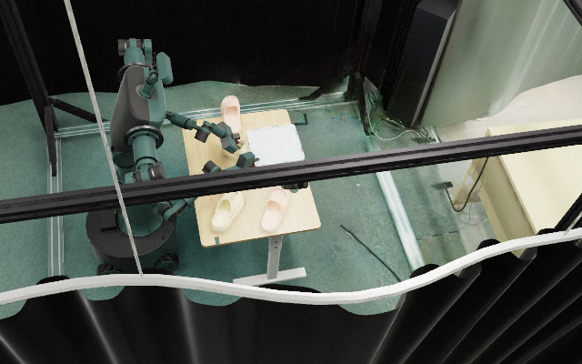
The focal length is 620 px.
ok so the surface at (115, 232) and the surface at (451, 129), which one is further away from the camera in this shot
The surface at (451, 129).
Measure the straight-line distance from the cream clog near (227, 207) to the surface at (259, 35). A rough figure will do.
1.5 m.
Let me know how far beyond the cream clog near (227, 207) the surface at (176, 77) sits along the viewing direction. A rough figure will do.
1.3 m.
